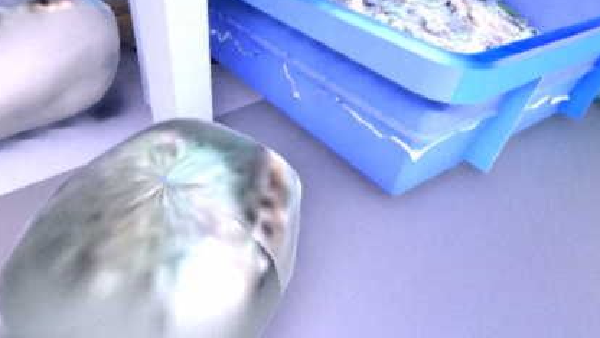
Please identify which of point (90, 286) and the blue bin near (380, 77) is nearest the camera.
point (90, 286)

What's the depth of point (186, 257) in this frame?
99 millimetres

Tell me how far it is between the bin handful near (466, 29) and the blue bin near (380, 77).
176 millimetres

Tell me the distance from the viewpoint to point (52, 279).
90 millimetres

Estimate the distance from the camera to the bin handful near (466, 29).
326 millimetres

